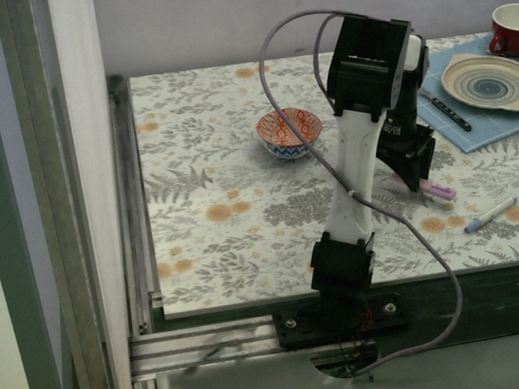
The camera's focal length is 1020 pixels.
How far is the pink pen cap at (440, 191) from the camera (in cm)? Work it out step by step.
True size ~ 4.4 cm
Edges: (430, 188), (455, 196)
Size in the image = sqrt((455 - 430)**2 + (196 - 188)**2) = 26 px
Distance from the camera = focal length * true size / size in the image = 1020 * 4.4 / 26 = 172.6 cm
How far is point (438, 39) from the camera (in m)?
2.192
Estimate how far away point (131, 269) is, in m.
1.717
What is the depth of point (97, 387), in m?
1.122
